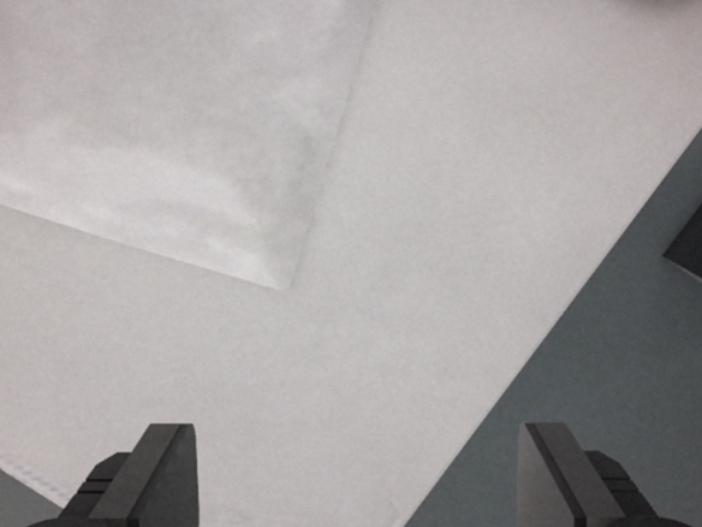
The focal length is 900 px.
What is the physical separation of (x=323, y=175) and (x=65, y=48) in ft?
0.31

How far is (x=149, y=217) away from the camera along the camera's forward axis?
0.987 feet

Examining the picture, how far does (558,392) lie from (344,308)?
798 millimetres

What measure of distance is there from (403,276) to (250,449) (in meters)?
0.08

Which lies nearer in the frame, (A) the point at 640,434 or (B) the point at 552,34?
(B) the point at 552,34

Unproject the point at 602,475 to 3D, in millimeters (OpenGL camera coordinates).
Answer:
(38, -32, -135)

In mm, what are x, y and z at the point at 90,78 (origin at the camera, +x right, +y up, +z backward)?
(-85, 60, -293)

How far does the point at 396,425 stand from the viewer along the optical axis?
0.32 metres

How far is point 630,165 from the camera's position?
29.6 cm

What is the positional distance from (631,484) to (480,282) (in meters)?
0.17

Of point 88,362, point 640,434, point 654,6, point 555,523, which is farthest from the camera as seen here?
point 640,434

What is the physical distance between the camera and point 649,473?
42.17 inches

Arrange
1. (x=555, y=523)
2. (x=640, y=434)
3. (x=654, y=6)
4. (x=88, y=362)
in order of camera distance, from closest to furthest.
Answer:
(x=555, y=523), (x=654, y=6), (x=88, y=362), (x=640, y=434)

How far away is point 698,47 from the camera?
28.9cm

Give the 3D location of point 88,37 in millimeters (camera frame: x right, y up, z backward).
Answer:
(-85, 73, -290)

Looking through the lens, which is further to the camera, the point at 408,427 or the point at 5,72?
the point at 408,427

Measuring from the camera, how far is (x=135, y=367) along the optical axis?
0.31 meters

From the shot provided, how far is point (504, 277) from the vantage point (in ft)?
1.00

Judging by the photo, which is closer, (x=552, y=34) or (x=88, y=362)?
(x=552, y=34)

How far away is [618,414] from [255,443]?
2.712 ft

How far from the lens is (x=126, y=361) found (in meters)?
0.31

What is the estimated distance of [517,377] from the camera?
105.2cm

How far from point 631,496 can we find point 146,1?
224mm
